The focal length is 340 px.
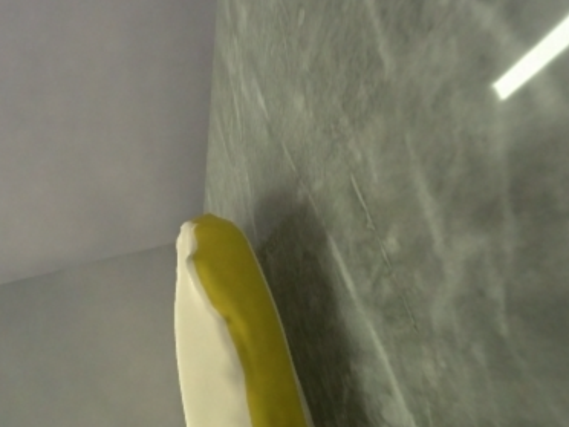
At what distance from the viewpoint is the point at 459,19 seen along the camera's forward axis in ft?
0.287

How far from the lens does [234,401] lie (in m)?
0.164

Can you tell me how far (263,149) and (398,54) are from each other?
12.3 cm

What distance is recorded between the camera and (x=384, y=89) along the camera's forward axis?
0.113 metres

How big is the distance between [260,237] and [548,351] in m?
0.207

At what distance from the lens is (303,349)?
0.231m

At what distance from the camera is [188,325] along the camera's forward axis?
0.217 meters

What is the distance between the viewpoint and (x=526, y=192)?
0.079 m

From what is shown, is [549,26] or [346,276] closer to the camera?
[549,26]

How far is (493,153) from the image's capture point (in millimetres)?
84

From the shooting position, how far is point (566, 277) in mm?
73

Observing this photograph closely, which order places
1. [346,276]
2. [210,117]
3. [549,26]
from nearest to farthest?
[549,26] < [346,276] < [210,117]

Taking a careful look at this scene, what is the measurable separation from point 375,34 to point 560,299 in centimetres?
8.4

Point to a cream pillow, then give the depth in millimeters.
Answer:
[230, 369], 163 millimeters

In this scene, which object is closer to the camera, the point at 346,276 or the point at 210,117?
the point at 346,276

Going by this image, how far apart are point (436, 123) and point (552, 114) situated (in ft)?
0.088

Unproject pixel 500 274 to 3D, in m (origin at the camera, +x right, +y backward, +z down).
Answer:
(0.050, -0.086, 0.017)

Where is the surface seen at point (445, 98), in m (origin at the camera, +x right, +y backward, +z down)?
(0.037, -0.094, -0.025)
